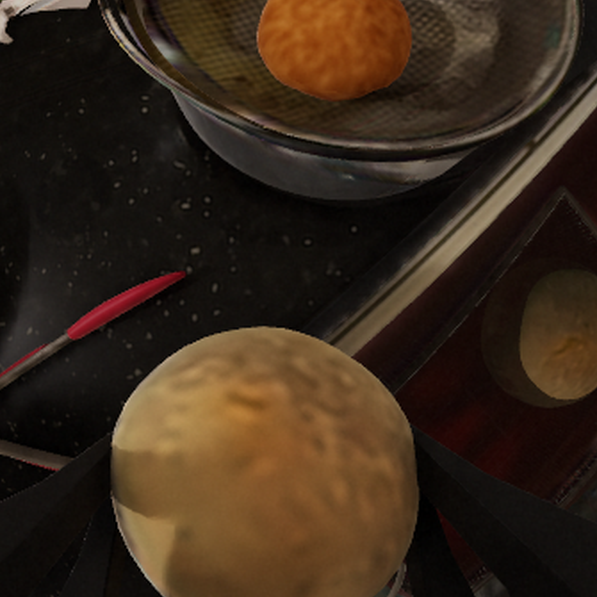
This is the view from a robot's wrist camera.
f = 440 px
Between the wire frying basket located at x=457, y=323 and the point at x=239, y=54, which is at greater depth?
A) the wire frying basket located at x=457, y=323 B) the point at x=239, y=54
B
Between the point at x=175, y=428 and the point at x=567, y=16, which is at greater depth?
A) the point at x=567, y=16 B) the point at x=175, y=428
A
Between the golden fried ball located at x=330, y=34 and the point at x=437, y=73, which is at greater depth?
A) the golden fried ball located at x=330, y=34 B) the point at x=437, y=73
B
Between the point at x=163, y=77 and the point at x=423, y=2, which is at greater depth?
A) the point at x=163, y=77 B) the point at x=423, y=2
B
what is distance between the point at x=307, y=464 and the wire frying basket located at x=457, y=323
A) 12.4 cm B) 27.7 cm C) 8.3 cm D) 18.6 cm
A
